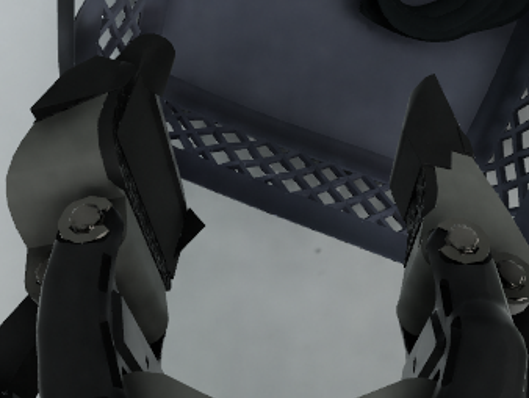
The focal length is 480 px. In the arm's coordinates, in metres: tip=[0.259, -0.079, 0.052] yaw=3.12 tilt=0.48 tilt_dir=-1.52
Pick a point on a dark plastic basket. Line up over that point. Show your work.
Dark plastic basket: pixel (244, 47)
Going straight down, the gripper lands at: (298, 36)
Gap right in the image ≈ -0.026 m
Gap up in the image ≈ -0.006 m
Image right, in the arm's axes = (cos(yaw), sin(yaw)) = (cos(3.12), sin(3.12)) = (-1.000, 0.022)
Image up, in the arm's axes = (-sin(yaw), cos(yaw)) = (-0.022, -1.000)
Move = gap right * image right + gap up * image up = -0.026 * (-1.000, 0.022) + (-0.006) * (-0.022, -1.000) = (0.026, 0.005) m
New position = tip + move = (0.259, -0.079) + (0.026, 0.005) = (0.285, -0.074) m
Distance to move = sqrt(0.026^2 + 0.005^2) = 0.026 m
Already lined up (within 0.02 m)? 0.026 >= 0.02, so no
